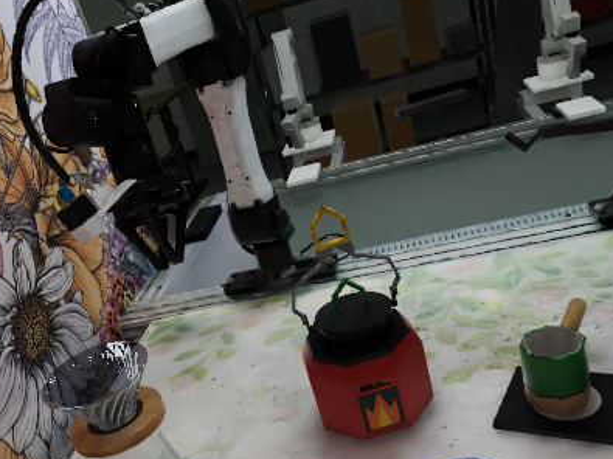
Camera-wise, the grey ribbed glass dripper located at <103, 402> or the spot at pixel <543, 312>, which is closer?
the grey ribbed glass dripper located at <103, 402>
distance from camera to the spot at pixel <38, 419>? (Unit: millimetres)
about 880 mm
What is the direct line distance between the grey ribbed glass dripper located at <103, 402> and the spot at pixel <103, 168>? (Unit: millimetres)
about 755 mm
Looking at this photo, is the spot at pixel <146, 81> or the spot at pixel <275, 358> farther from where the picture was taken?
the spot at pixel <275, 358>
